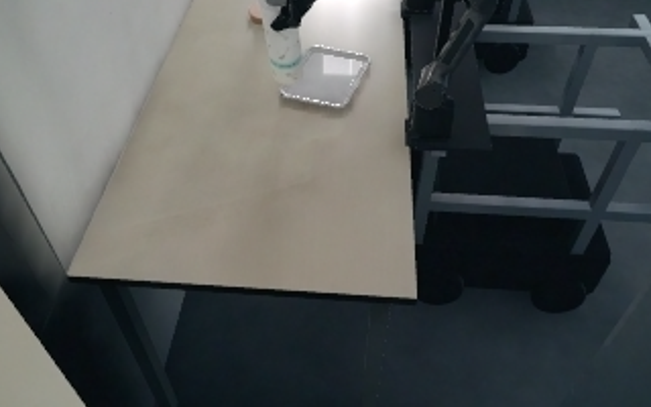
<question>what is distance between the white tray located at [346, 68] and pixel [409, 255]
Report lengths in m. A rough figure will do.</question>
<answer>In the real scene, the white tray located at [346, 68] and pixel [409, 255] are separated by 0.7 meters, point to point.</answer>
<question>how about the white tray located at [346, 68], is it farther than 1 meter from the camera</question>
<answer>yes</answer>
<question>I want to know how far pixel [395, 70] is from pixel [540, 375]. Report lengths in m. A rough figure will do.</question>
<answer>The direct distance between pixel [395, 70] and pixel [540, 375] works out to 1.0 meters.</answer>
